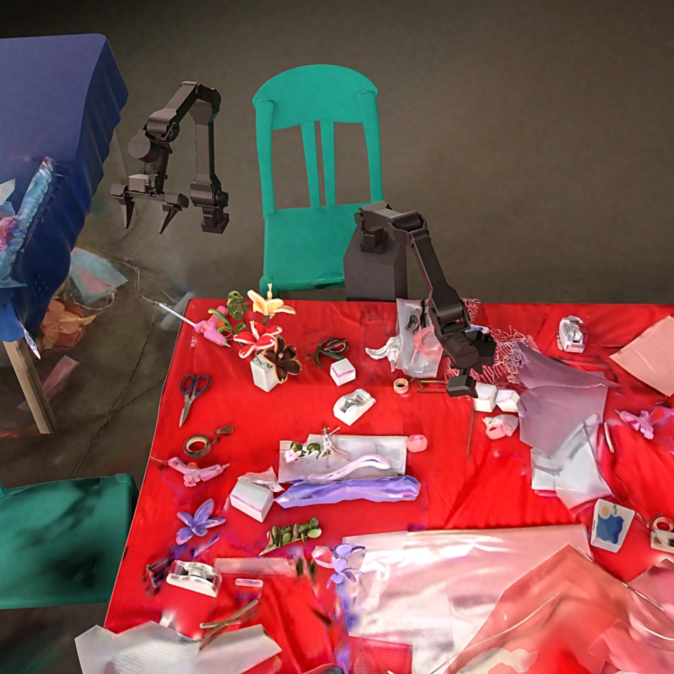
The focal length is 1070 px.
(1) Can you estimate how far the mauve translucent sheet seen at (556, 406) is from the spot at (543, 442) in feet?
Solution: approximately 0.4 ft
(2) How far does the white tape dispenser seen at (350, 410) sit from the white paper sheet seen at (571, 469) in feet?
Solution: approximately 1.8 ft
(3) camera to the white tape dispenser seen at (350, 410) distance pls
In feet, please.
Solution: approximately 8.5 ft
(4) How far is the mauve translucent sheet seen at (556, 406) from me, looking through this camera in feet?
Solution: approximately 8.5 ft
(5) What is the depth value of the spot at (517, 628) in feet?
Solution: approximately 7.2 ft
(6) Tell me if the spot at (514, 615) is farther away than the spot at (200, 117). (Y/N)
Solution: N
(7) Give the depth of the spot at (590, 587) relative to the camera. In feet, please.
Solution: approximately 7.4 ft
